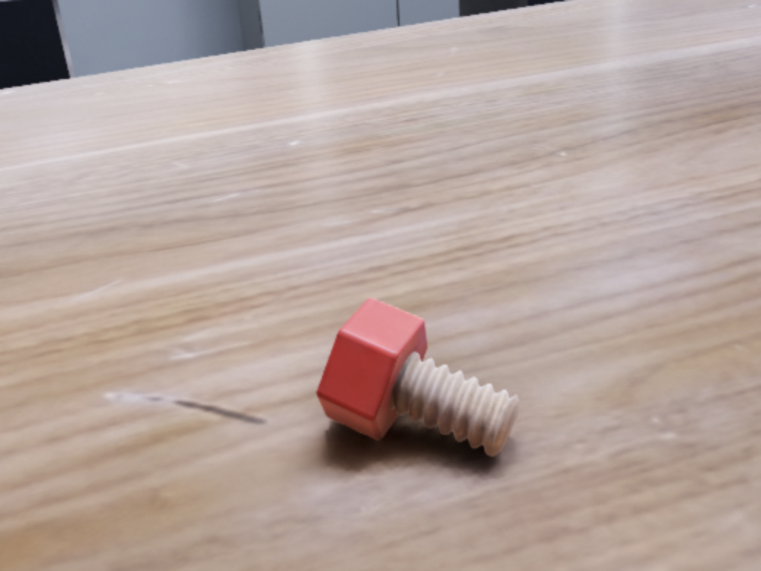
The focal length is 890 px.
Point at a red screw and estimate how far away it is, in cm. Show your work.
Location: (375, 344)
Opposite edges: (330, 350), (513, 425)
Apparent size = sqrt((513 - 330)^2 + (425 - 350)^2) = 198 px
Physical size ≈ 3.5 cm
Depth = focal length * physical size / apparent size = 890 * 3.5 / 198 = 15.7 cm
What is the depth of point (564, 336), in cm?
19.8
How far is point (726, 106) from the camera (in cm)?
31.4
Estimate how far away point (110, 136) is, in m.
0.339
